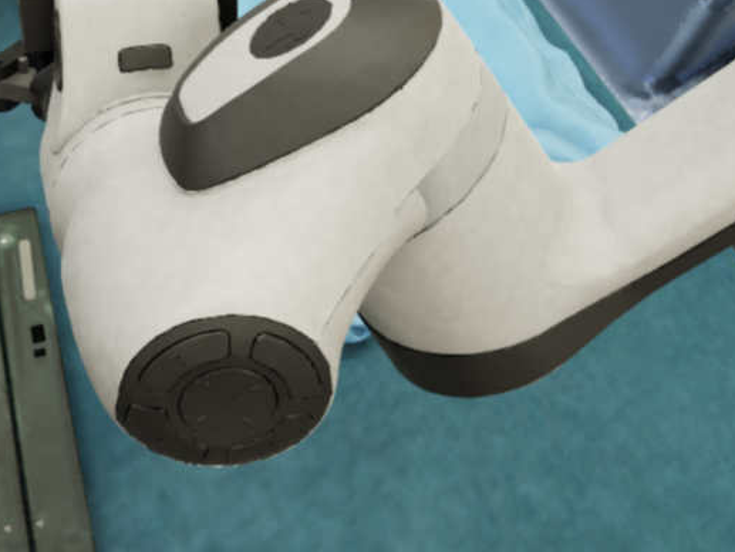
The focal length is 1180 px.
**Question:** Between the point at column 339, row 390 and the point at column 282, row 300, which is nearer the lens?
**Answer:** point at column 282, row 300

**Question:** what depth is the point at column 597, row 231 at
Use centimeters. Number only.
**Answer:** 44.9

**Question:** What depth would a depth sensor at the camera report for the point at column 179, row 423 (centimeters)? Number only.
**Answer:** 38.0

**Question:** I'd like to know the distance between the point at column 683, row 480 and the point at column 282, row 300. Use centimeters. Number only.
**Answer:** 51.5

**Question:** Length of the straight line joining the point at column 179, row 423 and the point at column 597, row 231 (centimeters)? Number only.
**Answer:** 17.4

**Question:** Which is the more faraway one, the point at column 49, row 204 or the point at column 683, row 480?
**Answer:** point at column 683, row 480

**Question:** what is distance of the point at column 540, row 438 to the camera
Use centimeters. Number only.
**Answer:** 79.6

